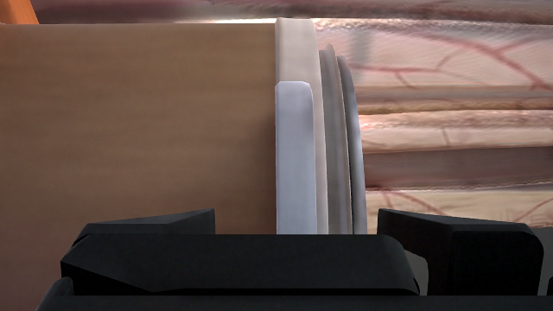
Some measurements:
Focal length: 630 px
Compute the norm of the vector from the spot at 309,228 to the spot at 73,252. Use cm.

Roughly 11.4 cm.

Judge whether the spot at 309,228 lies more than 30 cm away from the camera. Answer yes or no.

No.

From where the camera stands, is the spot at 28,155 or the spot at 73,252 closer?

The spot at 73,252.

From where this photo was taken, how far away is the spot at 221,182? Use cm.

Roughly 26.4 cm.

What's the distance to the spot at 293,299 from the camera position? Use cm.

Roughly 11.2 cm.

